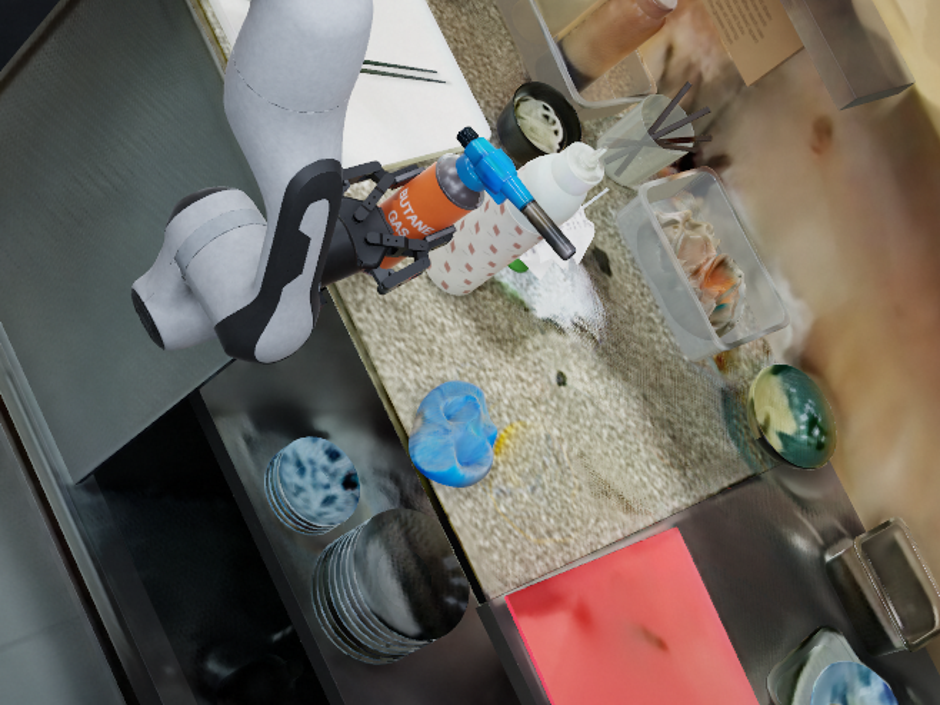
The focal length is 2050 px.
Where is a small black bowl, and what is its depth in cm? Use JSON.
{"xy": [507, 135], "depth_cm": 247.1}
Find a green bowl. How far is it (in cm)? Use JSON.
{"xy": [810, 428], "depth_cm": 258.7}
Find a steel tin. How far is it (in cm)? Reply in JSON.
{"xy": [897, 577], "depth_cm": 255.5}
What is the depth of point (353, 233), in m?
2.113
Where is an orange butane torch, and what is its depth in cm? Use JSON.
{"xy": [466, 175], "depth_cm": 210.1}
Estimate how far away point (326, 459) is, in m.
2.604
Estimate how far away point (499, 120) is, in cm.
248.9
